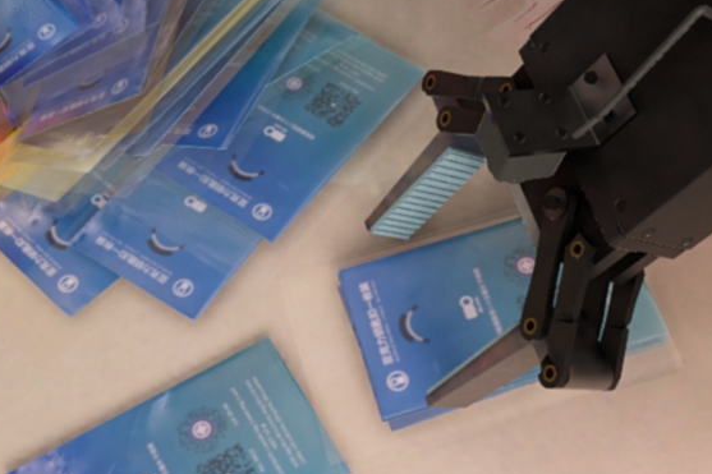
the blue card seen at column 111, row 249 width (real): 6 centimetres
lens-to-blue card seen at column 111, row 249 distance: 47 centimetres
